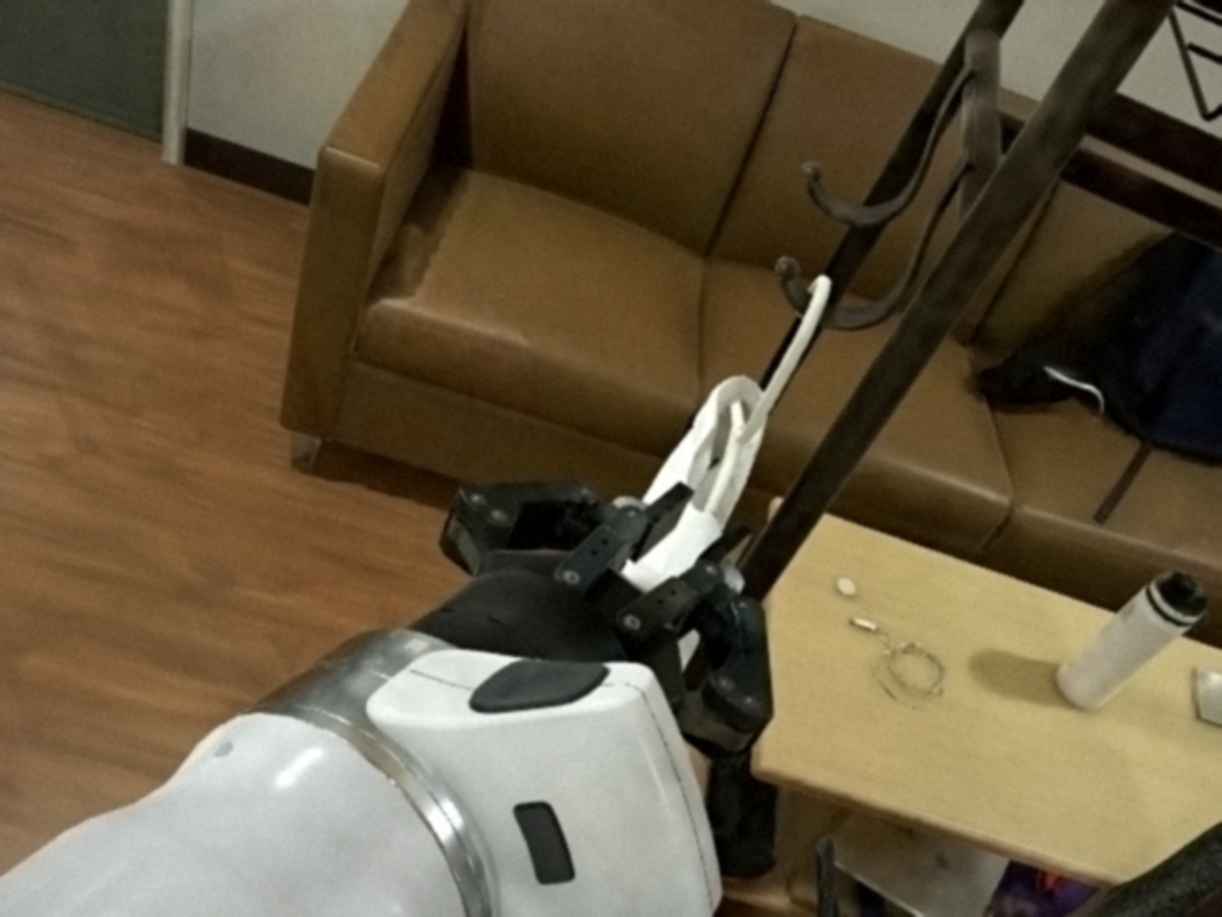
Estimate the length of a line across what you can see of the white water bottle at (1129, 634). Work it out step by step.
True size ≈ 7.8 cm
Edges: (1115, 616), (1151, 662)
Size in the image = √((1151 - 1115)² + (662 - 616)²) = 58 px
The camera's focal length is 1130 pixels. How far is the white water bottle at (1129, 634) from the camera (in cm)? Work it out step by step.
Distance from the camera = focal length · true size / size in the image = 1130 · 7.8 / 58 = 152.0 cm
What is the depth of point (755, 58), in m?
2.119
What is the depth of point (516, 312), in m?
1.900
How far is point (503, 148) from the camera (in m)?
2.194
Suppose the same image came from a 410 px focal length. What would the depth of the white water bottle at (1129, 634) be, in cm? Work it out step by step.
Distance from the camera = focal length · true size / size in the image = 410 · 7.8 / 58 = 55.1 cm
